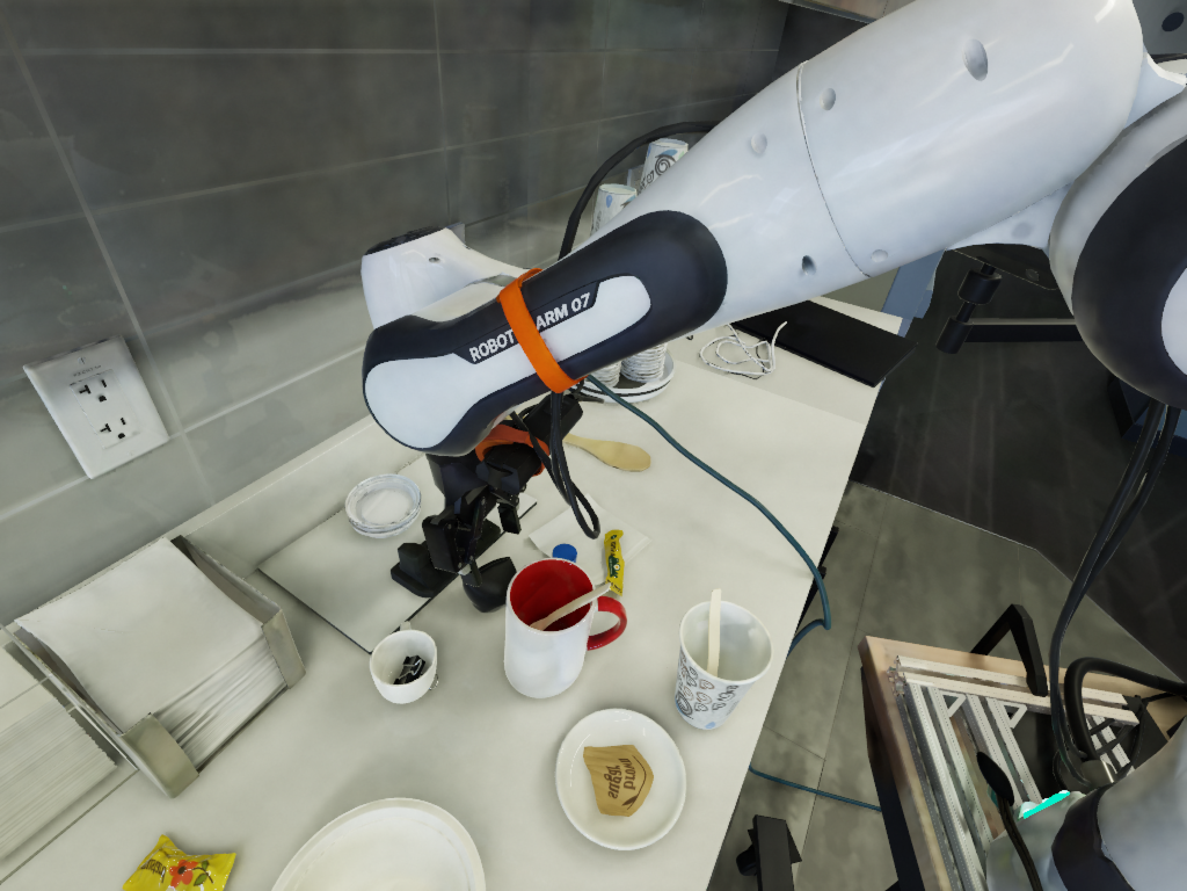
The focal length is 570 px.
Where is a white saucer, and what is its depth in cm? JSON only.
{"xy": [668, 788], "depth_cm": 52.2}
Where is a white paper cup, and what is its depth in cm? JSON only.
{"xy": [700, 711], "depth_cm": 55.4}
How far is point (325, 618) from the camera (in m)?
0.637
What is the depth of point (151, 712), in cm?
45.5
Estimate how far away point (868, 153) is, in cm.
23.5
